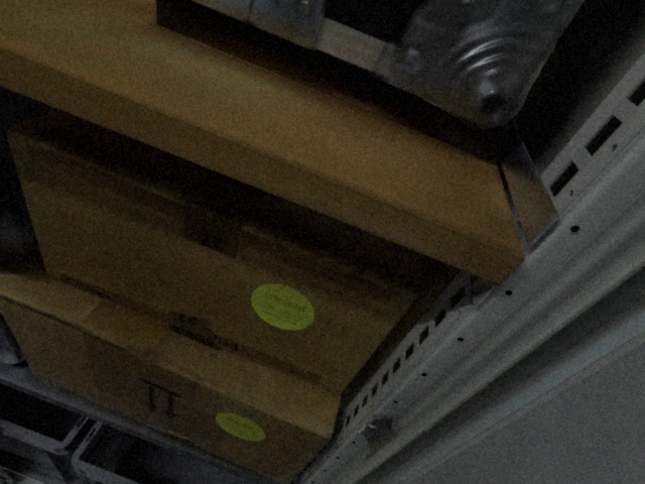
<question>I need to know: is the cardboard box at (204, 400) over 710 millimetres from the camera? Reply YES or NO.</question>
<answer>NO.</answer>
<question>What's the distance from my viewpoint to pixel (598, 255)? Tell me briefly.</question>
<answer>Looks like 166 millimetres.</answer>
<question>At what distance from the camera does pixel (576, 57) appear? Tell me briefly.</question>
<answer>I'd estimate 288 millimetres.</answer>
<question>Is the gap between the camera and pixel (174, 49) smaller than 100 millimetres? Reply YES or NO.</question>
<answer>NO.</answer>
